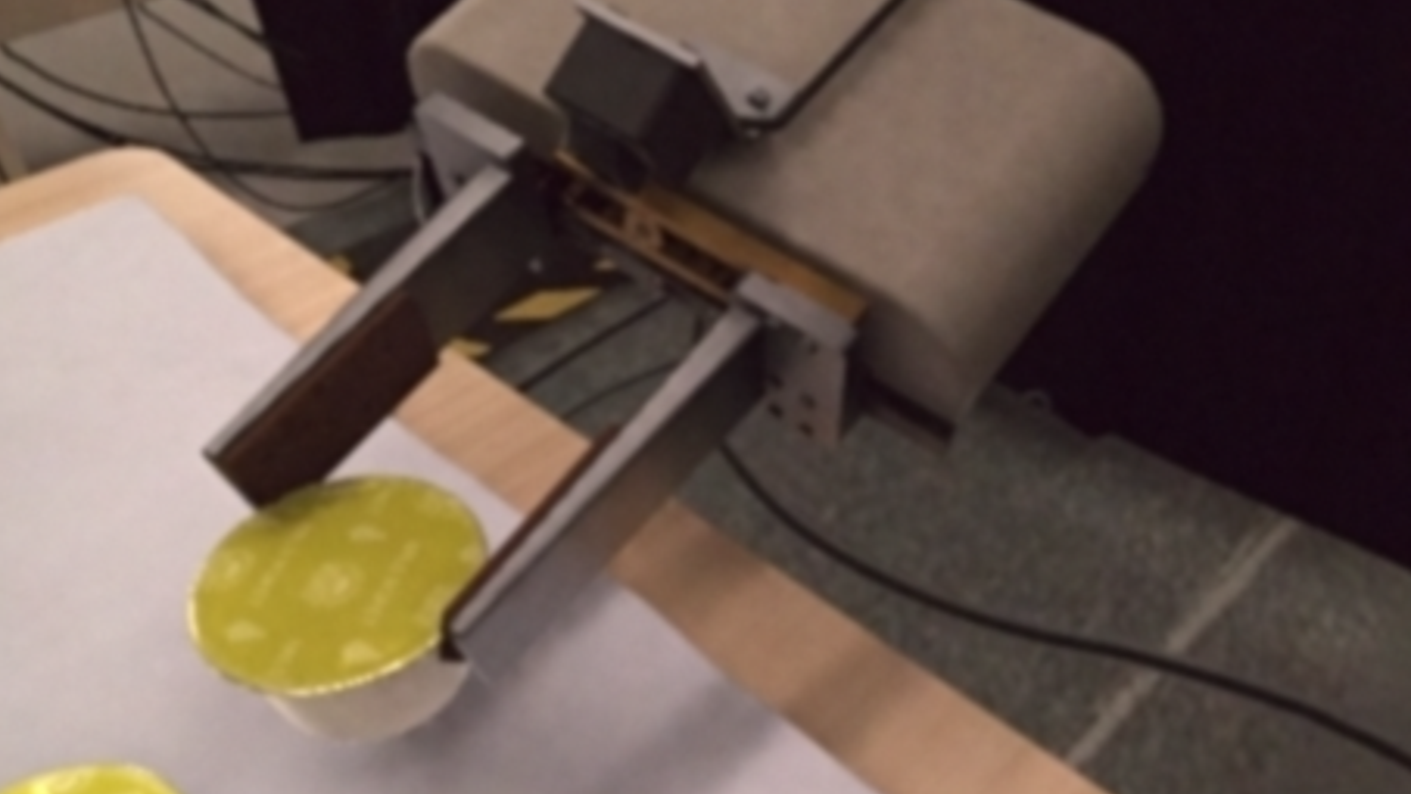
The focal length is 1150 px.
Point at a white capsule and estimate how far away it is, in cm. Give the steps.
Pixel: (347, 574)
Edge pixels: (277, 707), (423, 483)
Apparent size = √((423 − 277)² + (707 − 483)²) = 267 px
Physical size ≈ 5.0 cm
Distance = focal length × physical size ÷ apparent size = 1150 × 5.0 ÷ 267 = 21.5 cm
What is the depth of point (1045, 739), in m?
1.002
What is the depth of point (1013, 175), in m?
0.230
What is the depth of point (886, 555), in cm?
116.8
